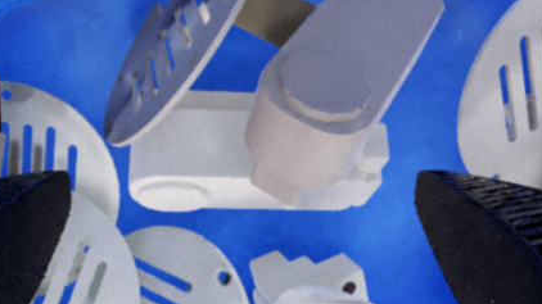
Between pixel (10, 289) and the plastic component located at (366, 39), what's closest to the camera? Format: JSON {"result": "pixel (10, 289)"}
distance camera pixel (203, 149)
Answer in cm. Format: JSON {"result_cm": 18.3}
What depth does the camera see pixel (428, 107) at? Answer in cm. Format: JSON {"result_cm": 21.8}
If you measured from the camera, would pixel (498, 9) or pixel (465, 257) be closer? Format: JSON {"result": "pixel (465, 257)"}
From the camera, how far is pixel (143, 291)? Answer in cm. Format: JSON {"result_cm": 22.4}
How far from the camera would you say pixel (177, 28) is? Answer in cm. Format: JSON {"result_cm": 16.2}
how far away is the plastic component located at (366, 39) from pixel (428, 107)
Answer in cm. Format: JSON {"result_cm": 6.3}
